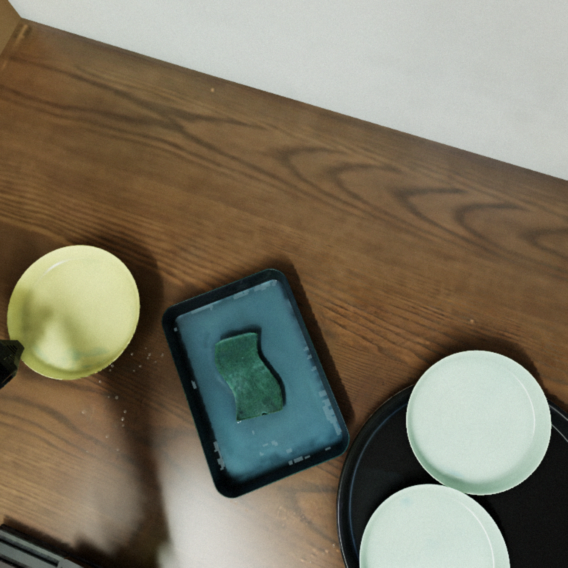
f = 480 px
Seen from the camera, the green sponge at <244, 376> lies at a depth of 0.66 m.
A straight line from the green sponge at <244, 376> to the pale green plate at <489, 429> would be 0.33 m long.
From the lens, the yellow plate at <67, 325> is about 0.66 m away.
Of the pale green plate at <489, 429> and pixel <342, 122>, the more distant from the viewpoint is pixel <342, 122>.
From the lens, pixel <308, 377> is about 0.67 m away.
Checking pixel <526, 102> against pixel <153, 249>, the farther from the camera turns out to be pixel <153, 249>.
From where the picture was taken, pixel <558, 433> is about 0.64 m away.
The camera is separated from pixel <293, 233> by 0.73 m.
